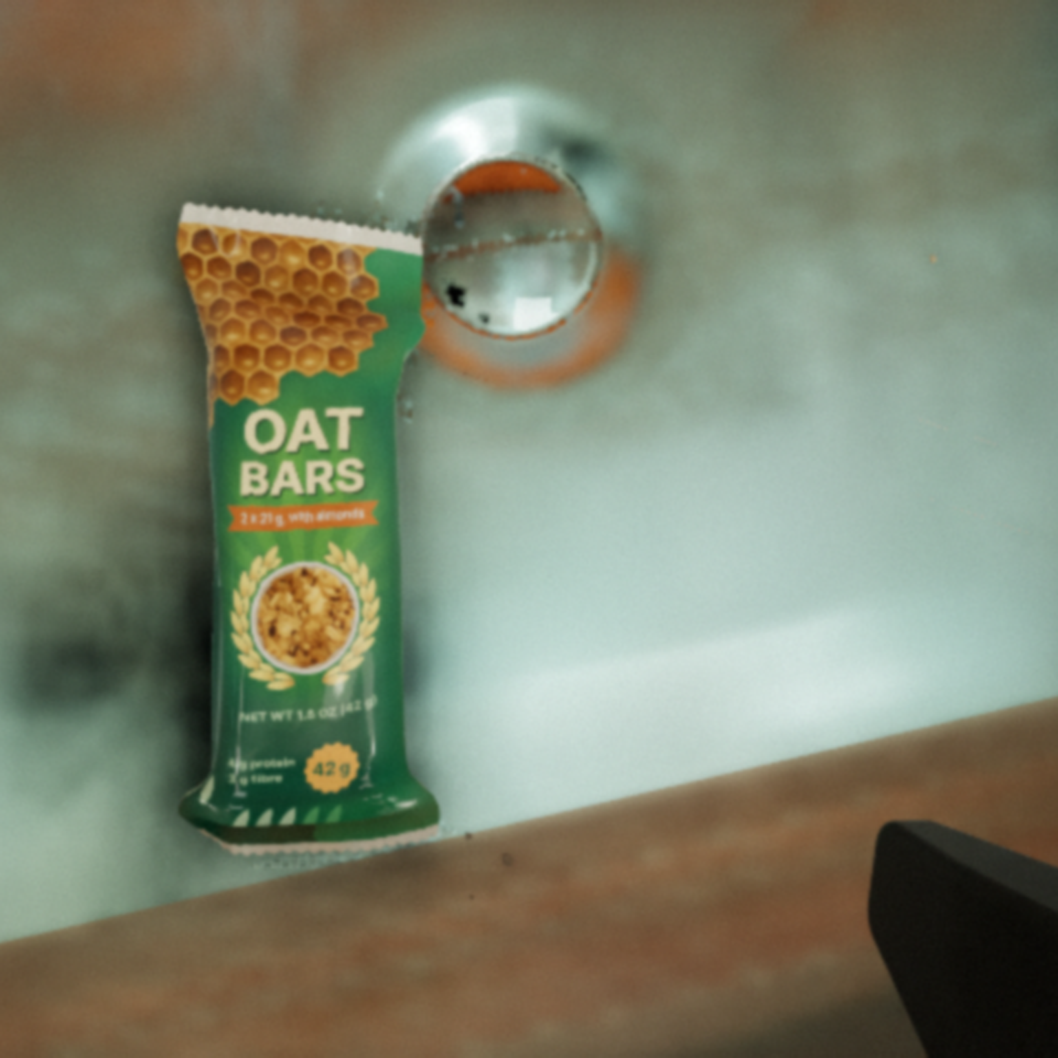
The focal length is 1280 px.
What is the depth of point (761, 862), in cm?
29.7
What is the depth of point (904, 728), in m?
0.309
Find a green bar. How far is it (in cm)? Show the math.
Pixel: (296, 721)
Edge pixels: (307, 216), (309, 850)
Apparent size = sqrt((309 - 307)^2 + (850 - 216)^2) = 634 px
Actual size: about 13.7 cm
Depth = focal length * actual size / apparent size = 1280 * 13.7 / 634 = 27.7 cm
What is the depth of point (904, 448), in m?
0.311
